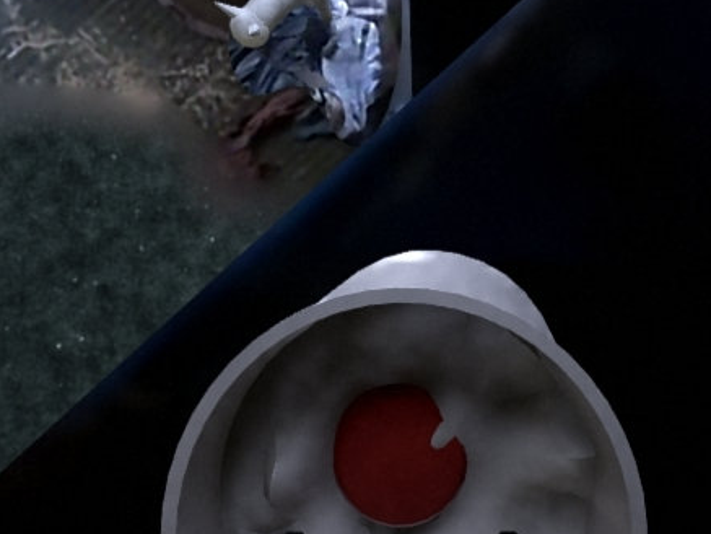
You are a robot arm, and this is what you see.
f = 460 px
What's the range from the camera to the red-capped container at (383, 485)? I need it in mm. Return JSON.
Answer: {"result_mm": 139}
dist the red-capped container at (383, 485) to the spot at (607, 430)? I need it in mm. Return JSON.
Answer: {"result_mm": 65}
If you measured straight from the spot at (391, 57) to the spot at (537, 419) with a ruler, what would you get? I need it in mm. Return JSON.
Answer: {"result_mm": 991}
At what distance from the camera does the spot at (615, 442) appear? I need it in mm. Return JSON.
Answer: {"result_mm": 106}
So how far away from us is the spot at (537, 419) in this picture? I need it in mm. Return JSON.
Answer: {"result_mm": 130}
